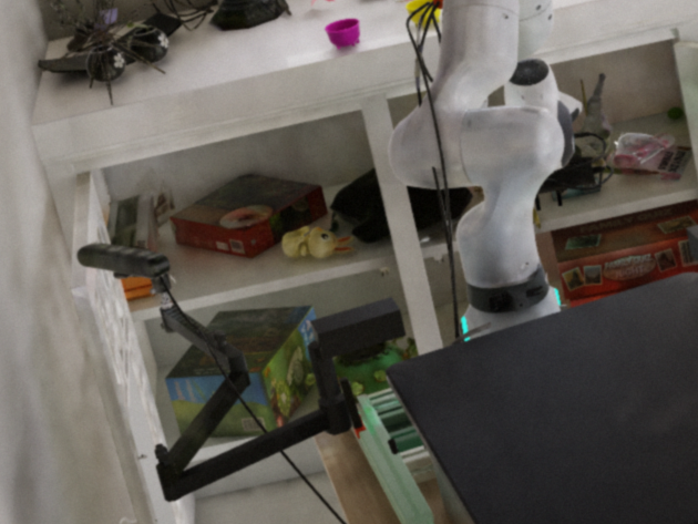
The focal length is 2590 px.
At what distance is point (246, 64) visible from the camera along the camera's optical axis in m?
4.338

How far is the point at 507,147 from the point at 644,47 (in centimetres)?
124.7

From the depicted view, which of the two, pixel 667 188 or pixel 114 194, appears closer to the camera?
pixel 667 188

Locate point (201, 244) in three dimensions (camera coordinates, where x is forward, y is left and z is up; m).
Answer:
(4.681, 0.268, 0.032)

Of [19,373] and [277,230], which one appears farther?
[277,230]

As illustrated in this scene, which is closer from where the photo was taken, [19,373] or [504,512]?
[504,512]

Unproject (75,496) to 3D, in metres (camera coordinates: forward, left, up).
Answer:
(3.901, 0.413, -0.355)

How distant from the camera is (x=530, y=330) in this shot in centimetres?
347.4

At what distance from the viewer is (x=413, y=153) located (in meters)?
3.641

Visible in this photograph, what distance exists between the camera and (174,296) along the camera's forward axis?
177.60 inches

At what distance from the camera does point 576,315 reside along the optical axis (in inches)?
137.17

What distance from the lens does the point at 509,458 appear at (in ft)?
10.337

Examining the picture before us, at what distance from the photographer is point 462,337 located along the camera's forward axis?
11.502 ft

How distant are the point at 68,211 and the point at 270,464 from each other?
893 millimetres

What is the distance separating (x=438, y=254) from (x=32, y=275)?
80.6 cm

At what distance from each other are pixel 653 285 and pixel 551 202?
1.026 meters

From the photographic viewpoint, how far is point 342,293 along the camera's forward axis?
4923 mm
